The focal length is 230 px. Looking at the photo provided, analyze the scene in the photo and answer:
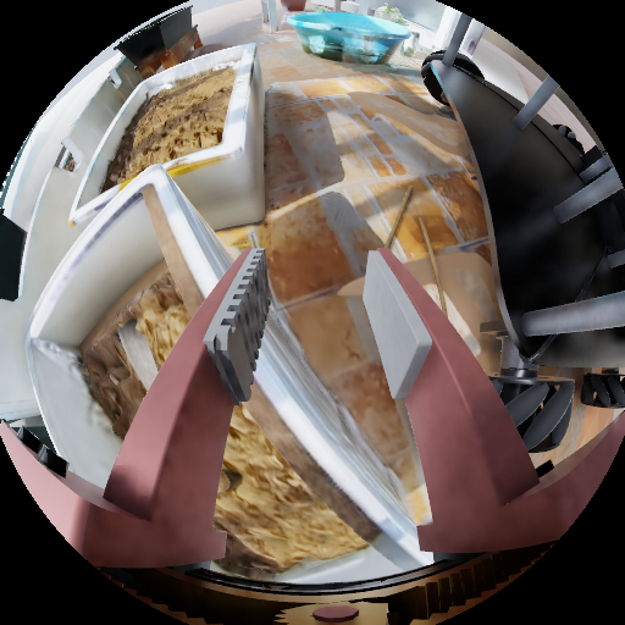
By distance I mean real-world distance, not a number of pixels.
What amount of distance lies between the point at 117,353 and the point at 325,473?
0.23 meters

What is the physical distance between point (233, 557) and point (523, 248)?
1.415 ft

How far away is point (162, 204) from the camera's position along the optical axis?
110 millimetres

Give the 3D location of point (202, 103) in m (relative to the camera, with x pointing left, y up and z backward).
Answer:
(0.169, 0.320, -0.220)

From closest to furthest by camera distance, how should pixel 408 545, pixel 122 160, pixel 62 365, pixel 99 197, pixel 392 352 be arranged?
pixel 392 352 < pixel 408 545 < pixel 62 365 < pixel 99 197 < pixel 122 160

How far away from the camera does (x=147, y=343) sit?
0.18 metres

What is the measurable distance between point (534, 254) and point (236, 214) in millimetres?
335

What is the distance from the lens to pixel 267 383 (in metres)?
0.10

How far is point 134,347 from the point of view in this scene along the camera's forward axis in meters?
0.17

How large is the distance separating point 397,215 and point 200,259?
275 mm

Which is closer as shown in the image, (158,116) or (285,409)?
(285,409)

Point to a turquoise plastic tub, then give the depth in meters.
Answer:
[326,51], 0.336 meters

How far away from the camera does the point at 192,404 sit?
0.03 metres

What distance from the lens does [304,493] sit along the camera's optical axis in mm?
161

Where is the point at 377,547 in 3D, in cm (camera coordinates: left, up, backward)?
(-4.0, -14.2, -8.4)

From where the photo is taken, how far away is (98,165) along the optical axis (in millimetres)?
182

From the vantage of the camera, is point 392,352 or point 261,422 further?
point 261,422

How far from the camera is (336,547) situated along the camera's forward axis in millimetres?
143
